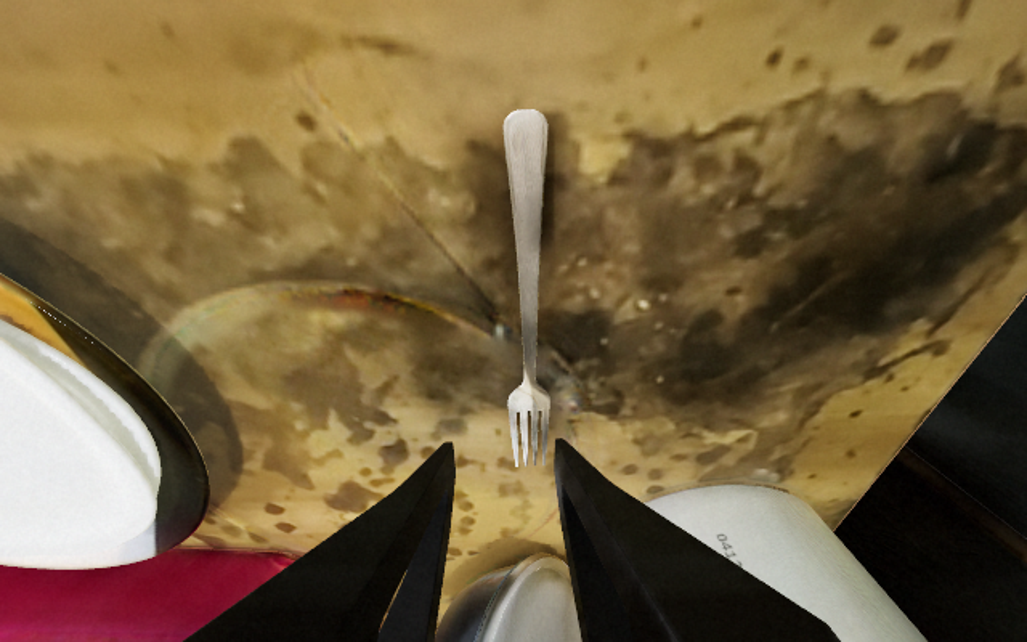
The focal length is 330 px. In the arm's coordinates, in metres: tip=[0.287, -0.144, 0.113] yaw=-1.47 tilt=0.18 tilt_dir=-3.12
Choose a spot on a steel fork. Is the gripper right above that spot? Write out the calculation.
Steel fork: pixel (523, 174)
Where the gripper would land: (504, 340)
Error right in the picture ~ 0.009 m
Error up in the picture ~ 0.081 m
Picture right, in the arm's axes = (cos(yaw), sin(yaw)) = (cos(-1.47), sin(-1.47)) = (0.101, -0.995)
Picture up, in the arm's axes = (-sin(yaw), cos(yaw)) = (0.995, 0.101)
Move = error right * picture right + error up * picture up = 0.009 * (0.101, -0.995) + 0.081 * (0.995, 0.101) = (0.082, -0.001) m
Goal = tip + move = (0.287, -0.144) + (0.082, -0.001) = (0.369, -0.145) m
Distance to move = sqrt(0.082**2 + (-0.001)**2) = 0.082 m
Lined up (within 0.02 m)? 0.082 >= 0.02, so no
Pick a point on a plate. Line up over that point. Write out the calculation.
Plate: pixel (36, 318)
Where the gripper would land: (504, 340)
Error right in the picture ~ -0.189 m
Error up in the picture ~ 0.033 m
Picture right, in the arm's axes = (cos(yaw), sin(yaw)) = (cos(-1.47), sin(-1.47)) = (0.101, -0.995)
Picture up, in the arm's axes = (-sin(yaw), cos(yaw)) = (0.995, 0.101)
Move = error right * picture right + error up * picture up = -0.189 * (0.101, -0.995) + 0.033 * (0.995, 0.101) = (0.014, 0.191) m
Goal = tip + move = (0.287, -0.144) + (0.014, 0.191) = (0.301, 0.047) m
Distance to move = sqrt(0.014**2 + 0.191**2) = 0.192 m
Lined up to begin with (within 0.02 m)? 0.192 >= 0.02, so no
